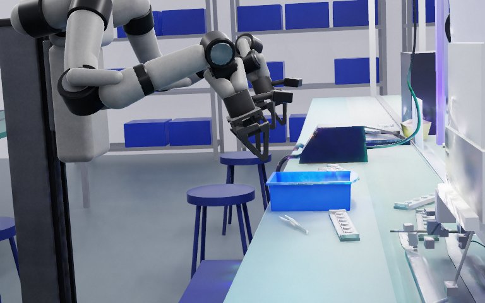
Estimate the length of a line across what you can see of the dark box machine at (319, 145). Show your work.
Physical size: about 12.3 cm
Edge pixels: (317, 125), (321, 163)
Size in the image = sqrt((321 - 317)^2 + (163 - 125)^2) = 38 px
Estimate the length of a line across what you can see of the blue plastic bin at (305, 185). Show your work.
Physical size: about 18.9 cm
Edge pixels: (269, 191), (351, 190)
Size in the image = sqrt((351 - 269)^2 + (191 - 190)^2) = 82 px
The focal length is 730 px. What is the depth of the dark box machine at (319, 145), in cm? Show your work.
Distance from the camera = focal length * physical size / size in the image = 730 * 12.3 / 38 = 236.3 cm
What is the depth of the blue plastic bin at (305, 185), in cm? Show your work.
Distance from the camera = focal length * physical size / size in the image = 730 * 18.9 / 82 = 168.3 cm
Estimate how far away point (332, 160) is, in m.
2.364
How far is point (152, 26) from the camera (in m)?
1.996
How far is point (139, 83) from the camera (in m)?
1.427
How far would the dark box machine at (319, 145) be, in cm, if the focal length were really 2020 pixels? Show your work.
Distance from the camera = focal length * physical size / size in the image = 2020 * 12.3 / 38 = 653.8 cm
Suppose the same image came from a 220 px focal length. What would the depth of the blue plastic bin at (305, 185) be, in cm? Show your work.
Distance from the camera = focal length * physical size / size in the image = 220 * 18.9 / 82 = 50.7 cm
